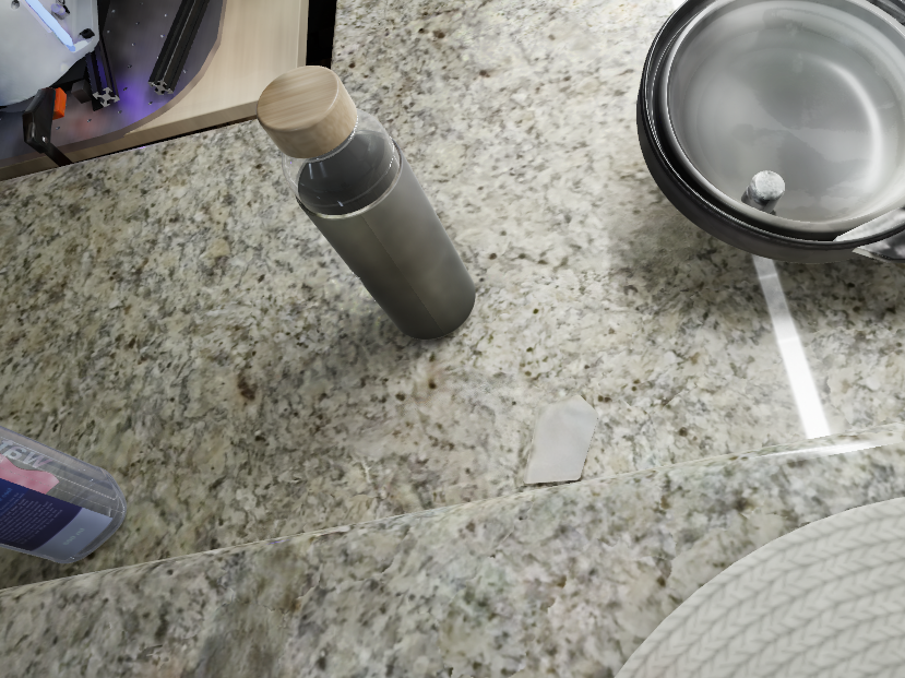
**Question:** Give your best guess for how wide the dark grey bottle at (411, 266) is. In inches, please. Reply in plain English.
**Answer:** Maybe 2.7 in.

**Question:** In this picture, how far from the camera is the dark grey bottle at (411, 266) in inches? Reply in plain English.
**Answer:** Somewhere near 19.8 in.

